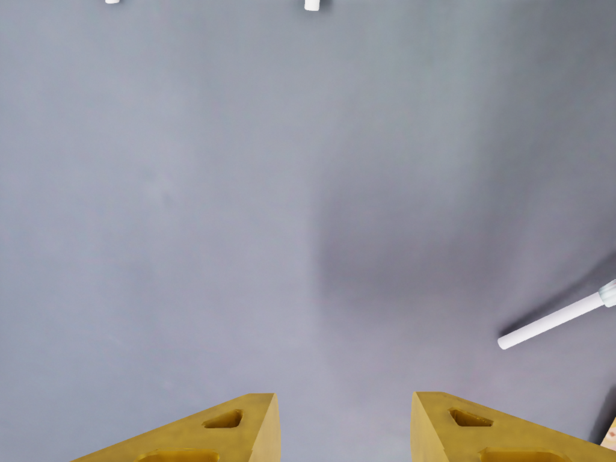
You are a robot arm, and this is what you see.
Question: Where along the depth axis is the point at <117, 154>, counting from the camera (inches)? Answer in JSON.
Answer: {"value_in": 5.5}

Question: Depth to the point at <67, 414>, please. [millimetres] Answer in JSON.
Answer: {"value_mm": 190}

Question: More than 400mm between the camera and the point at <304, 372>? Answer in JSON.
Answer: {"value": false}

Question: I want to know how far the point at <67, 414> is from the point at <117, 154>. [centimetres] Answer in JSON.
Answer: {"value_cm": 10.6}

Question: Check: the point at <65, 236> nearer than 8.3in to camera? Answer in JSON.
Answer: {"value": true}

